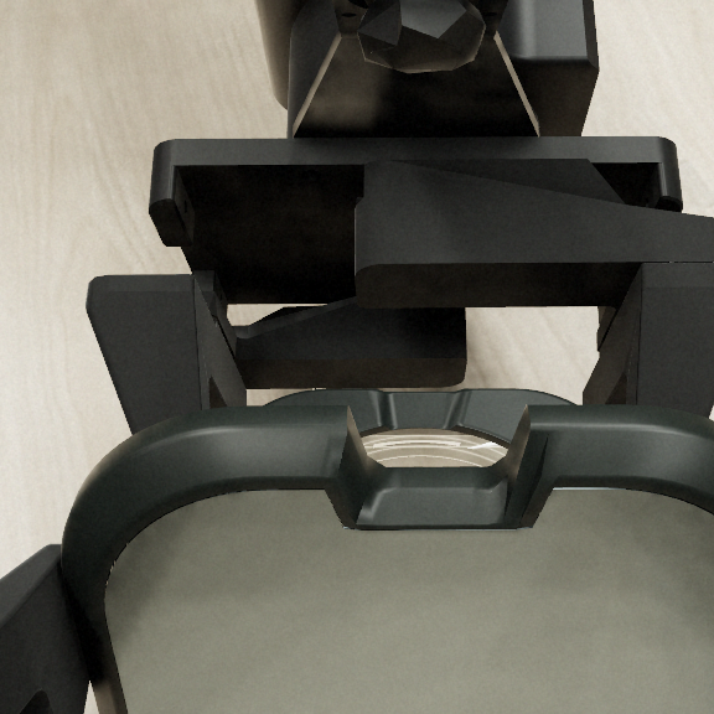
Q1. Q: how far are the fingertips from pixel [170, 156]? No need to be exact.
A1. 12 cm

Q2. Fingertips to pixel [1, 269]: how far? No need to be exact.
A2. 24 cm

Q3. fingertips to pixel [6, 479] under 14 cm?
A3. nope

